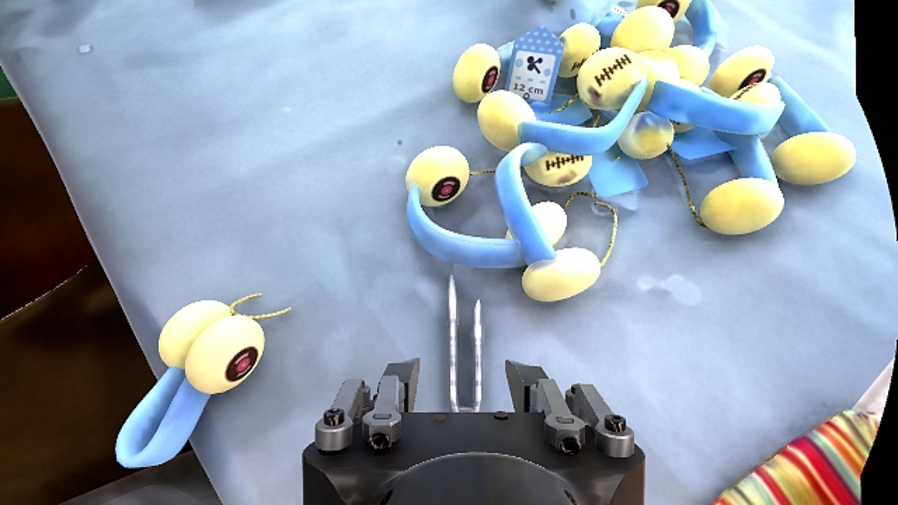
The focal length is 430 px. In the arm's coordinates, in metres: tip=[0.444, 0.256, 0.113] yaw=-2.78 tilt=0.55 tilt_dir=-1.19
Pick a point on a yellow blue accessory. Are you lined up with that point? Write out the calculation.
Yellow blue accessory: at (448, 174)
Where the gripper would land: (461, 373)
Error right in the picture ≈ -0.011 m
Error up in the picture ≈ 0.122 m
Picture right, in the arm's axes = (cos(yaw), sin(yaw)) = (cos(-2.78), sin(-2.78)) = (-0.935, -0.354)
Picture up, in the arm's axes = (-sin(yaw), cos(yaw)) = (0.354, -0.935)
Move = error right * picture right + error up * picture up = -0.011 * (-0.935, -0.354) + 0.122 * (0.354, -0.935) = (0.053, -0.110) m
Target = tip + move = (0.444, 0.256) + (0.053, -0.110) = (0.497, 0.146) m
Length of the move = sqrt(0.053^2 + (-0.110)^2) = 0.122 m
Lined up (within 0.02 m)? 0.122 >= 0.02, so no
